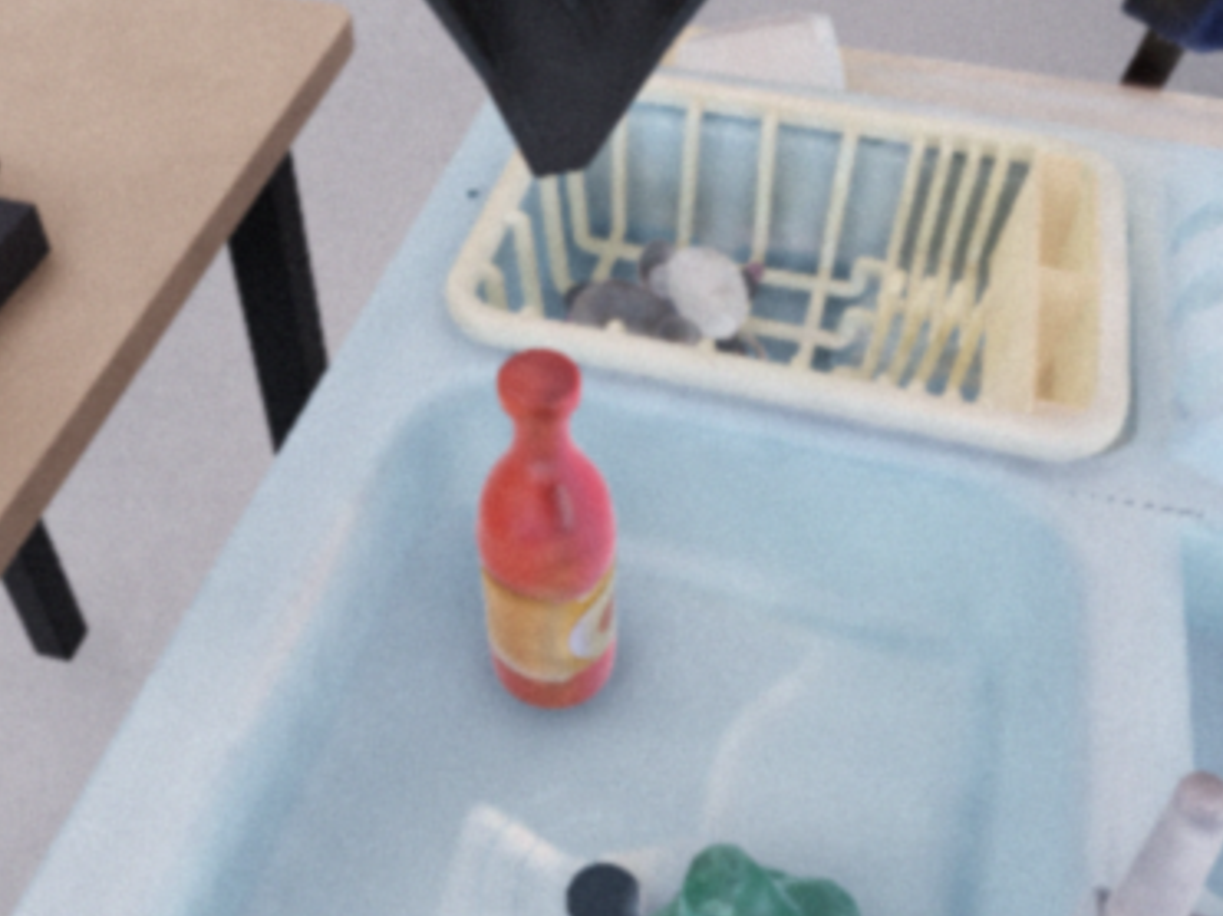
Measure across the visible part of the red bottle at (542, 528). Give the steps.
Physical size: about 3.3 cm
Edge pixels: (475, 528), (615, 528)
Size in the image = 615 - 475 = 140 px
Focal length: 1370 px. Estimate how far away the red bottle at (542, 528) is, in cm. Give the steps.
Distance from the camera = focal length * physical size / size in the image = 1370 * 3.3 / 140 = 32.3 cm
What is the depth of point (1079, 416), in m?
0.346
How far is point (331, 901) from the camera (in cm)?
32.2
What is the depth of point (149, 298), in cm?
56.8
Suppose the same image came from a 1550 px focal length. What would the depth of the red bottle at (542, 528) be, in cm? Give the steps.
Distance from the camera = focal length * physical size / size in the image = 1550 * 3.3 / 140 = 36.5 cm
